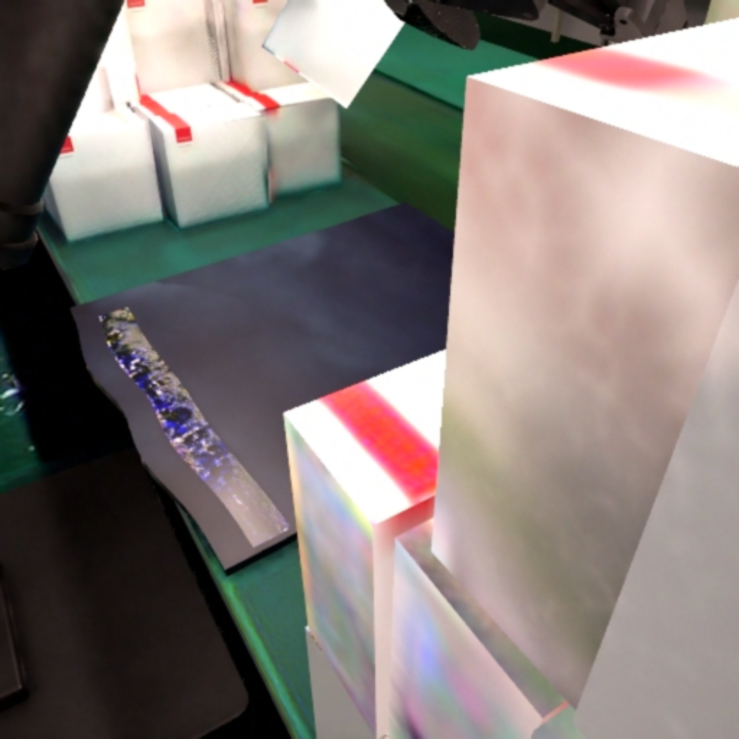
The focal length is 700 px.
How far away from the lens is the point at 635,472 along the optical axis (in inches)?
4.62

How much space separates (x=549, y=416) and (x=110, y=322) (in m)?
0.683

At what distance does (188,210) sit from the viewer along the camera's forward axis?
0.918m

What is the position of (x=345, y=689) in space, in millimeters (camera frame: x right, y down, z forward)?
(-10, 137, 299)

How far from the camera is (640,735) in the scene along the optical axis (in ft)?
0.456

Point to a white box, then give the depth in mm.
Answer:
(220,179), 916 mm

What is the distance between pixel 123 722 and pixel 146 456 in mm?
522

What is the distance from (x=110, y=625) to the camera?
1.015 metres

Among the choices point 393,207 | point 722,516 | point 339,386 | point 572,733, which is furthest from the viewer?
point 393,207

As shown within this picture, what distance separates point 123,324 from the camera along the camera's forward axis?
0.736 metres

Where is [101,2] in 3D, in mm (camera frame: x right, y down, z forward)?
(-93, -127, 241)

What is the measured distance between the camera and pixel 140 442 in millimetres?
594

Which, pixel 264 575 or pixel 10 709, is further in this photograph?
pixel 10 709

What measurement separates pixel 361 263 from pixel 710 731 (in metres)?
0.747

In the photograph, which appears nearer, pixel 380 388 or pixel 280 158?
pixel 380 388

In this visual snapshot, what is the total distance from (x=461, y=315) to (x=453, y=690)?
12.0 cm

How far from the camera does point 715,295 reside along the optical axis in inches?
3.67

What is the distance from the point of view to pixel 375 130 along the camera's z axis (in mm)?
1266
